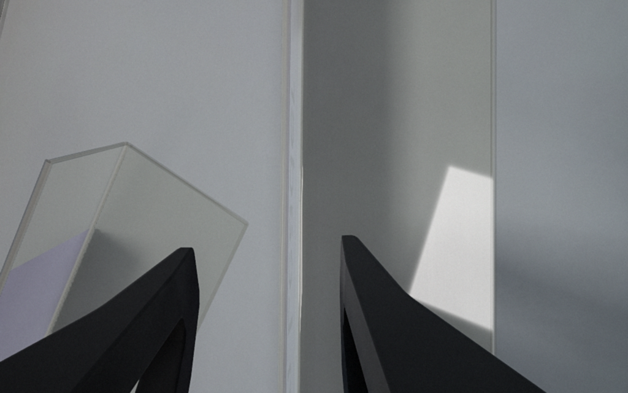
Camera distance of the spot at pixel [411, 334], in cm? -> 7.6 cm
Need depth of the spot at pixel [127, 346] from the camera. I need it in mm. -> 85 mm
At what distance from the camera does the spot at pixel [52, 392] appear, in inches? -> 2.7 in
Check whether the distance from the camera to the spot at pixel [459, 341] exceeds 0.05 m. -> Yes
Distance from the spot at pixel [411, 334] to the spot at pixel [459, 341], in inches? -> 0.2 in
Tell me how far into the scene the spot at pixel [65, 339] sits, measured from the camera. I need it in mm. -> 81 mm
